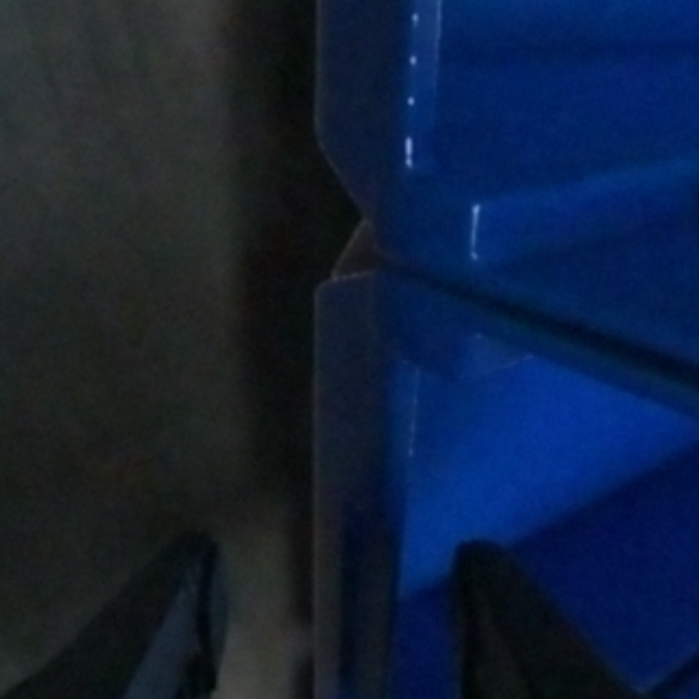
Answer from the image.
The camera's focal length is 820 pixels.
In camera coordinates, the surface at x=406, y=309 has a depth of 6.8 centimeters.
The surface at x=197, y=46 lies at roughly 8.9 centimeters from the camera.
The surface at x=44, y=529 lies at roughly 10.8 centimeters from the camera.
Straight-line distance, the surface at x=592, y=136 to the surface at x=406, y=309: 2.7 centimeters.
The depth of the surface at x=592, y=136 is 7.6 centimeters.
Seen from the camera, the surface at x=61, y=206 lies at a depth of 8.9 centimeters.
Between the surface at x=132, y=695 and the surface at x=521, y=484, the one closer to the camera is the surface at x=132, y=695.
The distance from the surface at x=132, y=695 to the surface at x=44, y=529 is 5.2 centimeters.
